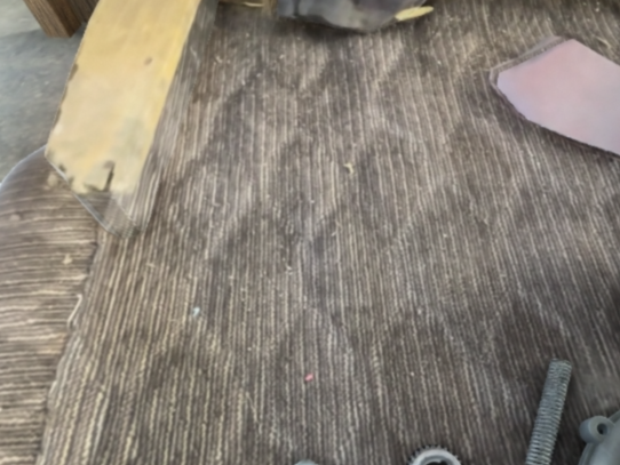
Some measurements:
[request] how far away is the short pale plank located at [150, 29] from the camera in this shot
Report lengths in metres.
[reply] 0.342
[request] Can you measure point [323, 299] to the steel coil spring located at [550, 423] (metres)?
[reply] 0.154
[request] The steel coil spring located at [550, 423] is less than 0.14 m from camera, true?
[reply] nope
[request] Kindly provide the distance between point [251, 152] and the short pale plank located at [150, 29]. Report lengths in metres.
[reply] 0.114
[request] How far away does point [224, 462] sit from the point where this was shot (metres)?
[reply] 0.235
